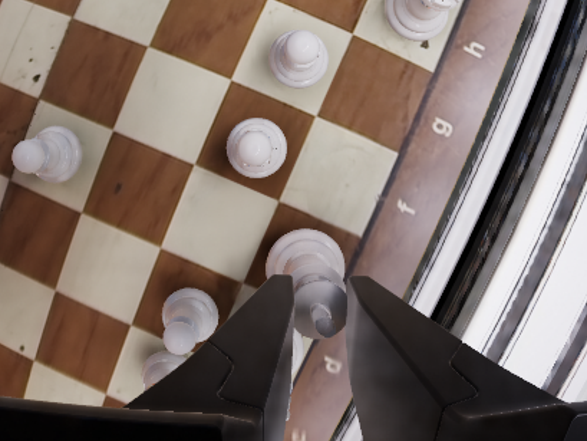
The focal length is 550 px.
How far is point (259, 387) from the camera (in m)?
0.064
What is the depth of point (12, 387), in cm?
16.2
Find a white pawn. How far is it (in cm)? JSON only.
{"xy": [244, 151], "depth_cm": 12.8}
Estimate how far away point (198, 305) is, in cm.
15.1
